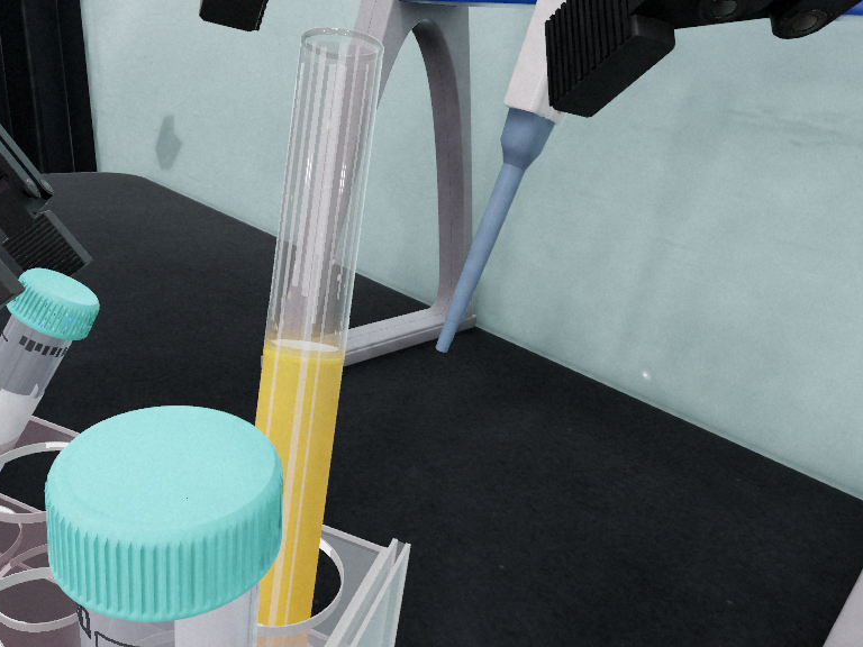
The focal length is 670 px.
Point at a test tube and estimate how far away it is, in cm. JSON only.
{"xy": [288, 594], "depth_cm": 14.6}
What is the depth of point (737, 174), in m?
0.342
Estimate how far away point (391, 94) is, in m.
0.509
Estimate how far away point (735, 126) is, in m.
0.339
